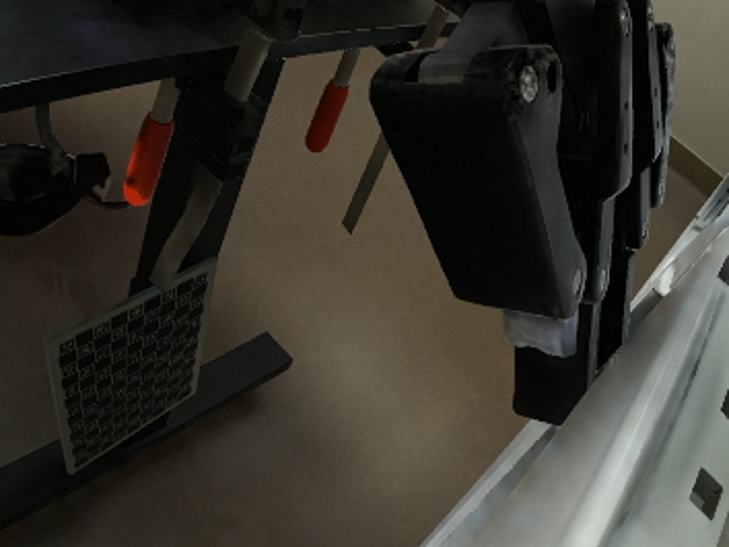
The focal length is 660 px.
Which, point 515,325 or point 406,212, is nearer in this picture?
point 515,325

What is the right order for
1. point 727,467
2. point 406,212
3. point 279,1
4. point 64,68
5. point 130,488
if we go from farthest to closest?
point 406,212 → point 130,488 → point 279,1 → point 64,68 → point 727,467

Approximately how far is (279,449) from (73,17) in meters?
0.863

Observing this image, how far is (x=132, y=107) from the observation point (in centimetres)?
156.9

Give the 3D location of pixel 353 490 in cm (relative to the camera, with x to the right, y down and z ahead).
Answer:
(-1.3, 36.0, 106.1)

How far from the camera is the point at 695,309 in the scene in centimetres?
10.4

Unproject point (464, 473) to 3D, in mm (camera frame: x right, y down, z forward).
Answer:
(188, 366, 1173)

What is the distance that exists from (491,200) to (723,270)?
40.0cm

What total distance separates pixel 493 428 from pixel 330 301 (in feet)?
1.376

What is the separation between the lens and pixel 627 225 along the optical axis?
0.560 feet

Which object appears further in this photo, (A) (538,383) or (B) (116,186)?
(B) (116,186)

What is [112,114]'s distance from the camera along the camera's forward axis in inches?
59.80

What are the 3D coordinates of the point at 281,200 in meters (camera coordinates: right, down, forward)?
(-0.194, -0.170, 1.528)

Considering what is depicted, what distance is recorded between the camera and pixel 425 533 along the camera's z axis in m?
1.053

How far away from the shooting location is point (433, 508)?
1.094m

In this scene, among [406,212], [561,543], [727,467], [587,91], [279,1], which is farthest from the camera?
[406,212]

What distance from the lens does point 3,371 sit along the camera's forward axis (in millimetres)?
942

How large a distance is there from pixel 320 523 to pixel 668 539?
0.985m

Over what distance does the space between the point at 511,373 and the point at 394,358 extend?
28.6cm

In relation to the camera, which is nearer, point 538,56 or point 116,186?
point 538,56

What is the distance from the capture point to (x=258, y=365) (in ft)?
3.462

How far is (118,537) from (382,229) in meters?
0.975

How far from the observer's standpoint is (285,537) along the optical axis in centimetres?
95.3
